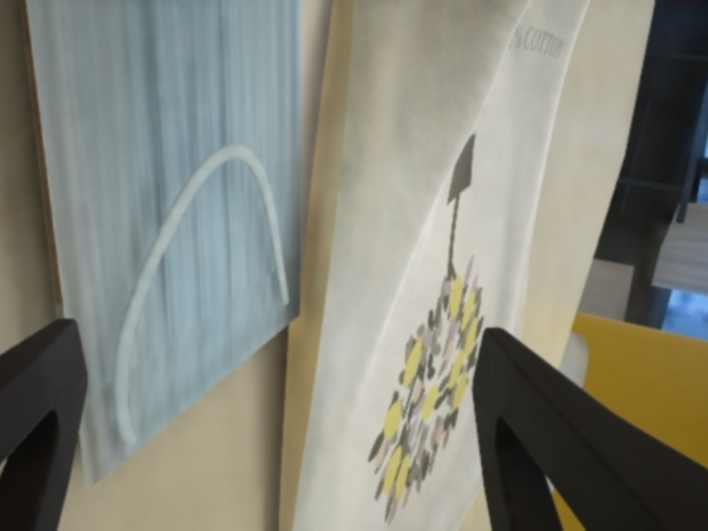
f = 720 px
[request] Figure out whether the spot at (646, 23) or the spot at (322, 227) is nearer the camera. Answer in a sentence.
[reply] That's the spot at (322, 227).
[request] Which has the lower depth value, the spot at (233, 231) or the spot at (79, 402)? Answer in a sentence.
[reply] The spot at (79, 402) is closest.
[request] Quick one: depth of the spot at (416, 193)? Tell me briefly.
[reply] Maybe 25.6 centimetres.
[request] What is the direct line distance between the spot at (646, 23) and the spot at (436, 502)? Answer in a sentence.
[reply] I get 96.5 centimetres.
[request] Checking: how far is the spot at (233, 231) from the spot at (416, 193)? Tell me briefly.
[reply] approx 9.0 centimetres
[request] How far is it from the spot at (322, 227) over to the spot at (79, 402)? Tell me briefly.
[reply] Best guess: 11.3 centimetres.
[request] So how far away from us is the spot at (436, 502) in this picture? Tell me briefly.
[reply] 48.6 centimetres, roughly.
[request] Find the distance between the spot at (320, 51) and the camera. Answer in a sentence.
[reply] The camera is 21.1 centimetres from the spot at (320, 51).
